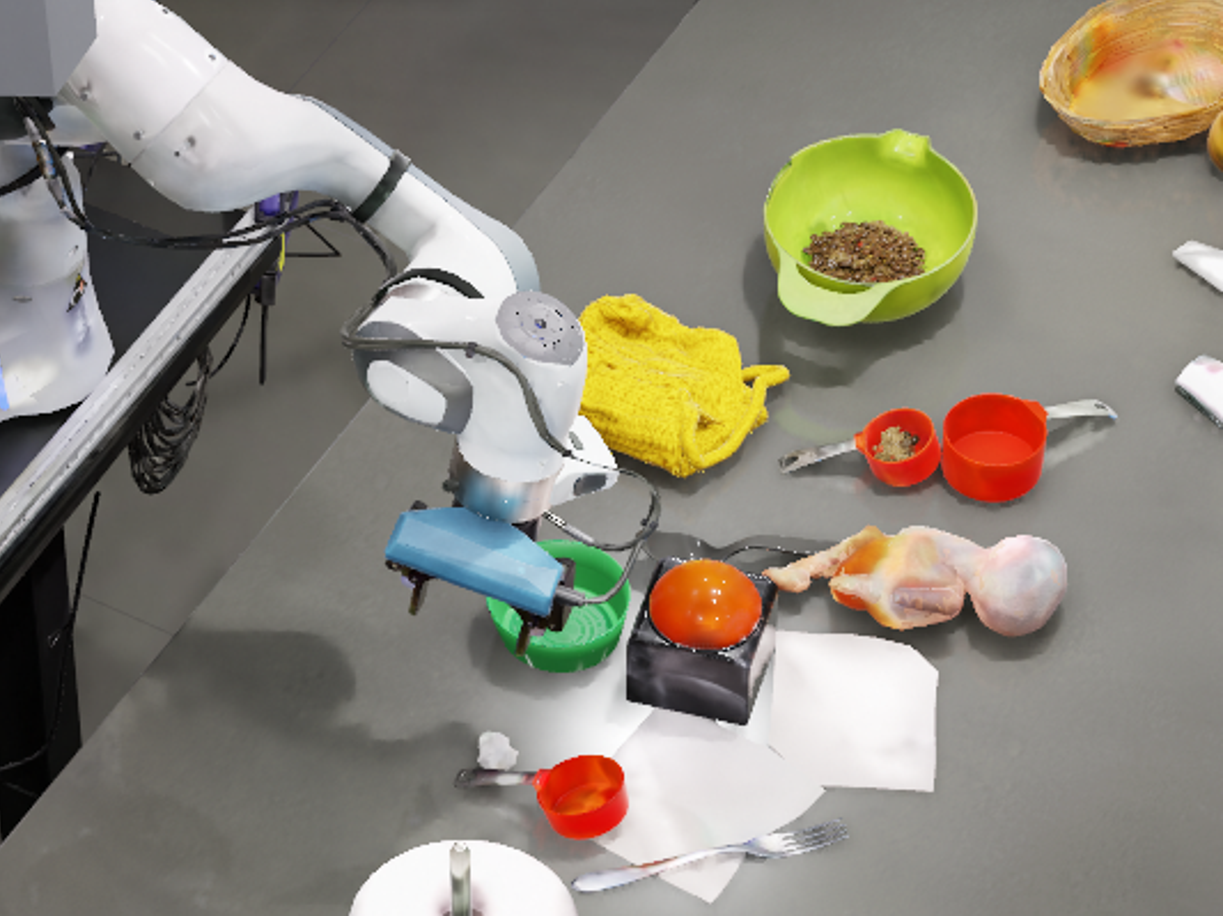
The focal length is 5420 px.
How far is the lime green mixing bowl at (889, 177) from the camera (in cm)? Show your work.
Actual size ~ 19.1 cm
Edge pixels: (766, 241), (977, 213)
Size in the image = sqrt((977 - 766)**2 + (241 - 213)**2) = 213 px
Depth = focal length * actual size / size in the image = 5420 * 19.1 / 213 = 486.0 cm
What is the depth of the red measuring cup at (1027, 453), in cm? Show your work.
Actual size ~ 7.9 cm
Edge pixels: (1025, 493), (1031, 402)
Size in the image = sqrt((1031 - 1025)**2 + (493 - 402)**2) = 91 px
Depth = focal length * actual size / size in the image = 5420 * 7.9 / 91 = 470.5 cm
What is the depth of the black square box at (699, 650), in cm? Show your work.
Actual size ~ 13.1 cm
Edge pixels: (685, 713), (719, 562)
Size in the image = sqrt((719 - 685)**2 + (713 - 562)**2) = 155 px
Depth = focal length * actual size / size in the image = 5420 * 13.1 / 155 = 458.1 cm
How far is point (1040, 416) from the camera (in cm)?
459.7
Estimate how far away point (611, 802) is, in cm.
430.8
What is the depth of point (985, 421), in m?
4.638
